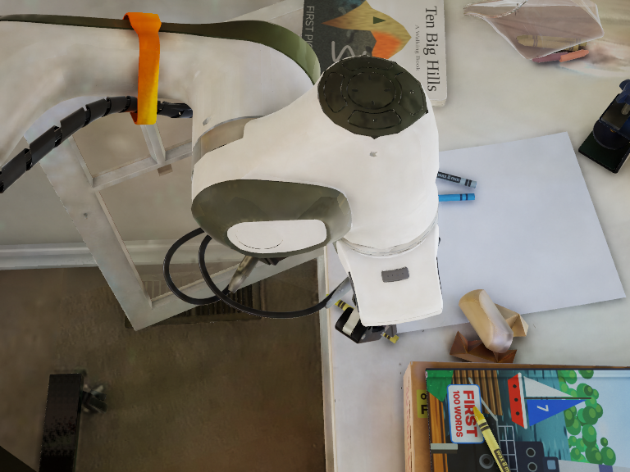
The point at (198,401) appears at a camera distance of 76.7 inches.
Depth comparison of the translucent plastic bag at (522,26) and the yellow crayon at (499,458): the farther is the translucent plastic bag.
From the viewpoint of this photo, the point at (111,260) is 63.2 inches away.
distance from the translucent plastic bag at (522,26) to the point at (198,401) is roughly 49.5 inches
The photo places the point at (355,380) at a depth of 33.6 inches.
